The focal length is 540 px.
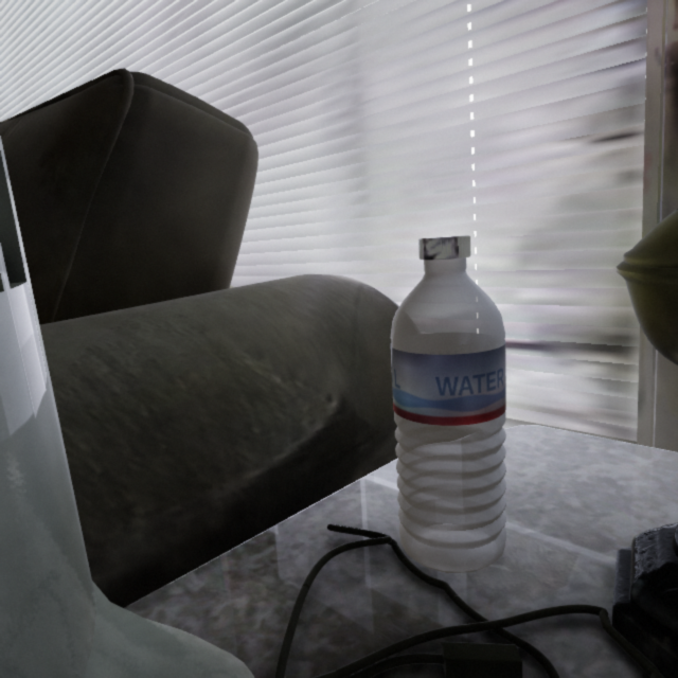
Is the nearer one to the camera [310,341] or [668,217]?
[668,217]

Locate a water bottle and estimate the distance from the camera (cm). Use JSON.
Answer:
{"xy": [460, 479], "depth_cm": 30.0}

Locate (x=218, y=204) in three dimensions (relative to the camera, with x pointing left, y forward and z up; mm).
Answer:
(118, 530, 131)

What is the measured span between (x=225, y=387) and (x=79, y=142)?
247mm

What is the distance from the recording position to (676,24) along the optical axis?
18.39 inches

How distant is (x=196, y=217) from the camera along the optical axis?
520mm

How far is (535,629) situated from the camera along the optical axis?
10.48 inches

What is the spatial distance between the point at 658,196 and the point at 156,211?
0.467 metres

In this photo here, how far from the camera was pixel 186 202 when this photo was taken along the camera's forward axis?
50.6cm

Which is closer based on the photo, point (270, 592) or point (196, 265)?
point (270, 592)

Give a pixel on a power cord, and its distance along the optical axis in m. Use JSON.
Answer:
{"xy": [473, 657], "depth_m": 0.238}

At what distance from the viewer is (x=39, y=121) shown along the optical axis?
1.639ft

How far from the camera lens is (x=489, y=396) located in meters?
0.294

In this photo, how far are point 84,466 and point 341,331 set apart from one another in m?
0.241

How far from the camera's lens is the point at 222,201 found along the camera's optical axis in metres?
0.532

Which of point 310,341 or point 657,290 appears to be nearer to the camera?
point 657,290

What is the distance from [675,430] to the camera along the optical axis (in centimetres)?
52.8

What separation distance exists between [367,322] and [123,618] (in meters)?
0.358

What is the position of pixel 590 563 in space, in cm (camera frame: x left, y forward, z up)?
(-14.7, 31.6, -13.1)
